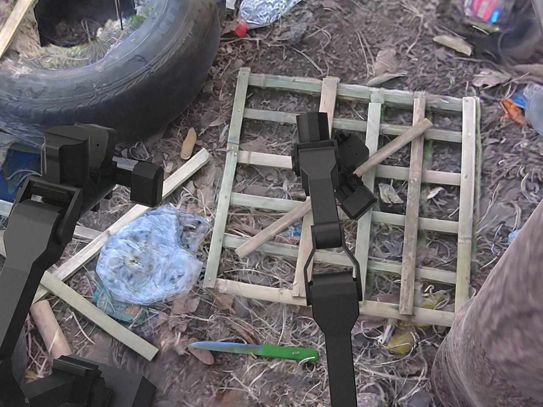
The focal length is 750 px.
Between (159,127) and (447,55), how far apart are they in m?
0.658

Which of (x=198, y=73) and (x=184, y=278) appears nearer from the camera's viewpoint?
(x=184, y=278)

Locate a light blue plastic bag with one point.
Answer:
(168,265)

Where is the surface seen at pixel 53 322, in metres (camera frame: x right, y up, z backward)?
(-0.424, -0.231, -1.453)

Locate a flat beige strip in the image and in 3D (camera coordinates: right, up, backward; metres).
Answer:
(268, 235), at (-0.005, -0.061, -1.450)

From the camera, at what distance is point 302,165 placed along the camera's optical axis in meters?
1.231

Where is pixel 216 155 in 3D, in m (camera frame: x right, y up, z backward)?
(-0.118, 0.102, -1.594)

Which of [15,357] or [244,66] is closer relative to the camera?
[15,357]

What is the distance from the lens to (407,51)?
66.13 inches

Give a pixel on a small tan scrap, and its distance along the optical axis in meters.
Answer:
(184,151), 1.589 meters

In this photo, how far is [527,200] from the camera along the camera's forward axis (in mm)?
1503

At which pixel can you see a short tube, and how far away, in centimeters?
(50, 335), 143.5 centimeters

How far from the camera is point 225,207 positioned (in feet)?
4.961

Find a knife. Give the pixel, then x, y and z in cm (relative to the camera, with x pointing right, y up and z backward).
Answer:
[264, 349], at (-1.2, -27.5, -139.9)

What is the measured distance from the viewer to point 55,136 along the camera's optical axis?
37.88 inches

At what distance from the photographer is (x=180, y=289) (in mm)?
1431

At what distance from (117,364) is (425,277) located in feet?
2.020

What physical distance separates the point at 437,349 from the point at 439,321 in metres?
0.052

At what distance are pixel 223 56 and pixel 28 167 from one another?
1.610 feet

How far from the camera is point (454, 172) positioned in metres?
1.538

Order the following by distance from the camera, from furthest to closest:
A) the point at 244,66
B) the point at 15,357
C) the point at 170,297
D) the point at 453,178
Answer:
the point at 244,66
the point at 453,178
the point at 170,297
the point at 15,357

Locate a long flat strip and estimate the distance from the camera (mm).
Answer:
(76, 304), 1476 mm

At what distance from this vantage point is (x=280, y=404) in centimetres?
136.3
